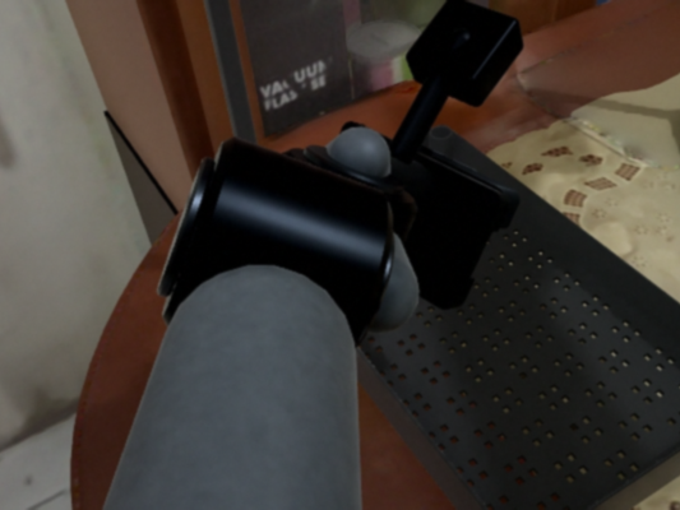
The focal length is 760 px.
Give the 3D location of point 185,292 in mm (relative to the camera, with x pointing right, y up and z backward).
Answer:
(-43, -11, -212)

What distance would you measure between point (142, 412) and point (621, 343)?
1.093 feet

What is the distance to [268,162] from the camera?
8.79 inches

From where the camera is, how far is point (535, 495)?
0.373m

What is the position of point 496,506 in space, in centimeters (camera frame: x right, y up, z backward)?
(7.7, -12.3, -37.1)

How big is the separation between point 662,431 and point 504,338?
9.7 cm

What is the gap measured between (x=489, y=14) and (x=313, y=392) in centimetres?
25.2

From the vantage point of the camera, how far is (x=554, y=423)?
40.1 centimetres

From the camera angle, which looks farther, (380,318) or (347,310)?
(380,318)

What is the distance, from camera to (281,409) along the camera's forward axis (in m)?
0.163

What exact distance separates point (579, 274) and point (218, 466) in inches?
14.60

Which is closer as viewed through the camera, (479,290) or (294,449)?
(294,449)

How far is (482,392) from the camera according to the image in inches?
16.51

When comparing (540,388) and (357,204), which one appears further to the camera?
(540,388)

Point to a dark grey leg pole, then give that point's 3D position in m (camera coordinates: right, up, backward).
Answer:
(237, 105), at (-0.059, 0.087, -0.439)

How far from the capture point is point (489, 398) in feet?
1.365

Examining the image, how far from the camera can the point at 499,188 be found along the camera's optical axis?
370mm

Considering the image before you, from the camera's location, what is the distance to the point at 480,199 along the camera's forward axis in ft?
1.210
